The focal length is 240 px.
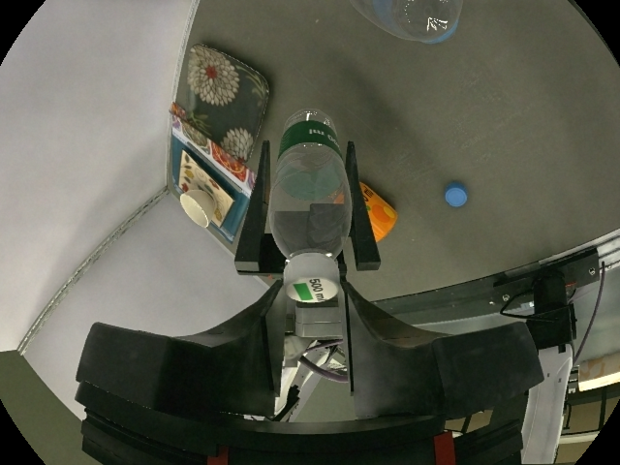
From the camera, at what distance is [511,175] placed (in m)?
0.229

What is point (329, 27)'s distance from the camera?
0.225 metres

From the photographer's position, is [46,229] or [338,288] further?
[46,229]

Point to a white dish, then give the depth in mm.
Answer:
[203,202], 598 mm

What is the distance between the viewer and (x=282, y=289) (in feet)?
0.413

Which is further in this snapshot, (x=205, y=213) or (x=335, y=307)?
(x=205, y=213)

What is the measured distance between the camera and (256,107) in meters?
0.353

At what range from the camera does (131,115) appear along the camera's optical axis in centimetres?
40.8

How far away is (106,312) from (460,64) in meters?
1.098

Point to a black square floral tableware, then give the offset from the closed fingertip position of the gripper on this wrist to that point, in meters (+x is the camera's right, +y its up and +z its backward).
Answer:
(216, 113), offset (-0.187, 0.261, -0.279)

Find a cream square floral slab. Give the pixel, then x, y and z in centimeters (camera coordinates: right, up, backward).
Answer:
(223, 204), at (-23.7, 7.5, -63.1)

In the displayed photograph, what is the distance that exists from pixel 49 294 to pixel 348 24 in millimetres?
1090

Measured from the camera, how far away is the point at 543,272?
0.253 metres

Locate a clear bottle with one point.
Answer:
[298,179]

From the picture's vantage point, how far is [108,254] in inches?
26.88

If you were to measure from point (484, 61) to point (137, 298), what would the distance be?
3.482ft

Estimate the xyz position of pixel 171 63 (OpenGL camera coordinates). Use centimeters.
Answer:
(-30.6, 37.5, -38.4)

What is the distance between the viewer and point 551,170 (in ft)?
0.616

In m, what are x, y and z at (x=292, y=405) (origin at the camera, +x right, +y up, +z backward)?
(-0.036, -0.344, -0.397)

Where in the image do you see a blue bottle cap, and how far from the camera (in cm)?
[454, 198], 28.9 cm

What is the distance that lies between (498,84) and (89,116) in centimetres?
65.1

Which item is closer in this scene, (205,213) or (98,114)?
(98,114)
